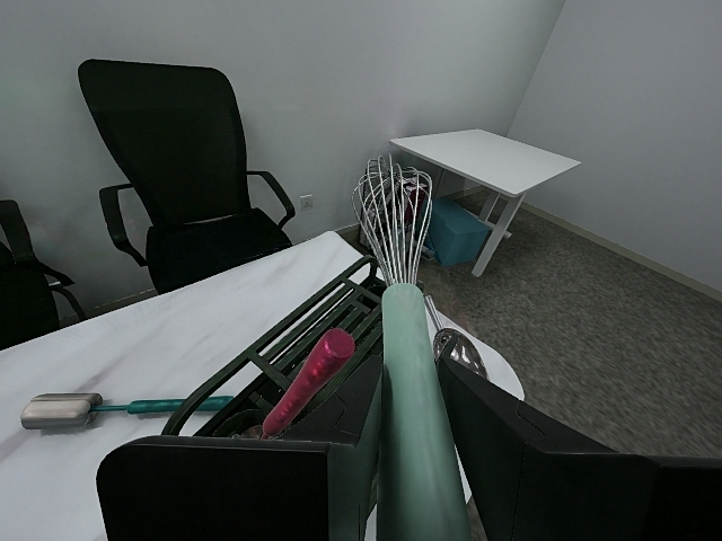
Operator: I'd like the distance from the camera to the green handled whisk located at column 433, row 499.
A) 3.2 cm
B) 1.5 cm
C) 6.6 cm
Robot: C
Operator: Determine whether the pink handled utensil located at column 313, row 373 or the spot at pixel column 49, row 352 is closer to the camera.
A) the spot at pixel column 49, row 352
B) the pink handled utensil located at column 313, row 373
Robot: B
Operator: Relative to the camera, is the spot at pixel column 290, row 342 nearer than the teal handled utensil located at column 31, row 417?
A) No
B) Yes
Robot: B
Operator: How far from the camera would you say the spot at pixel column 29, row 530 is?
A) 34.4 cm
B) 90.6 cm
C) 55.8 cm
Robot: A
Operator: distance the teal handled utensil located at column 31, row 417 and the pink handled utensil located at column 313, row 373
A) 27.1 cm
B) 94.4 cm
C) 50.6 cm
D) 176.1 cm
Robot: C
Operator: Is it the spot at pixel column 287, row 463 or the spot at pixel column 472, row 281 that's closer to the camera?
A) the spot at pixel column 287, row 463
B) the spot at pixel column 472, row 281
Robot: A
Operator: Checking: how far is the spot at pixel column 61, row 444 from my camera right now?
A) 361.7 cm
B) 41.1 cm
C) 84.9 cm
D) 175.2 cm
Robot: B
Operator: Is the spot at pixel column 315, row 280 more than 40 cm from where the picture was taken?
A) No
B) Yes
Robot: B
